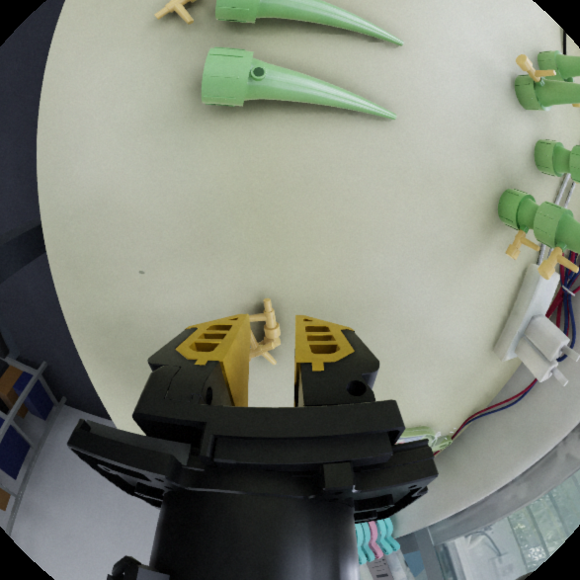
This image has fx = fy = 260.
Tell me: point (225, 215) or the white electrical block at (537, 289), which is nearer the camera? Point (225, 215)
What is the depth value of point (168, 84)? 10.0 centimeters
Depth to point (229, 9), please. 6.7 centimeters
